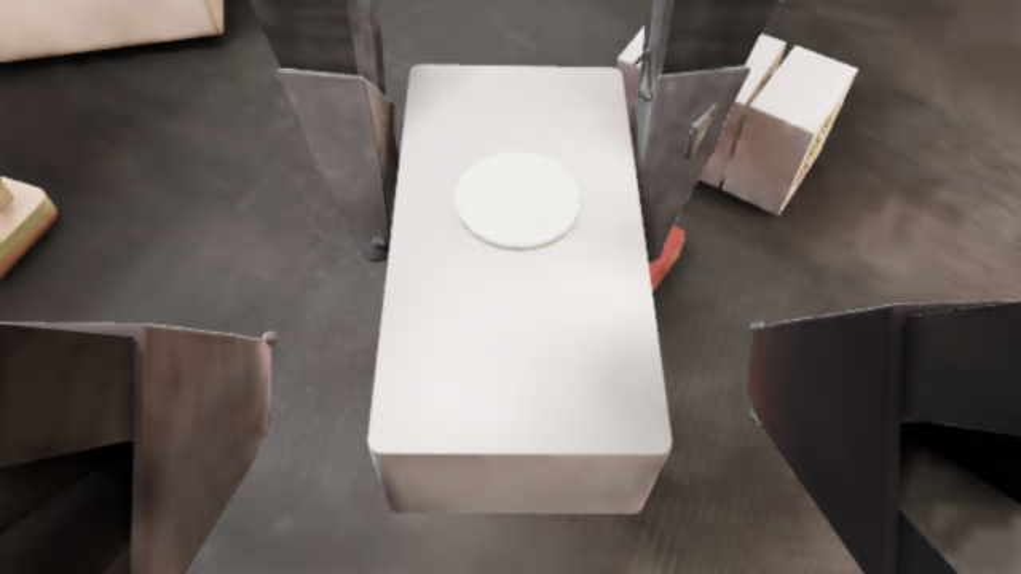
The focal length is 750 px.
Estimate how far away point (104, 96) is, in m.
0.283
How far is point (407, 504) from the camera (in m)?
0.099
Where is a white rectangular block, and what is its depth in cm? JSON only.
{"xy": [570, 354], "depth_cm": 9.3}
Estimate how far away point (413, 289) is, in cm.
9.8
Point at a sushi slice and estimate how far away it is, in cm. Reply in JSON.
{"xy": [798, 109], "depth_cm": 22.4}
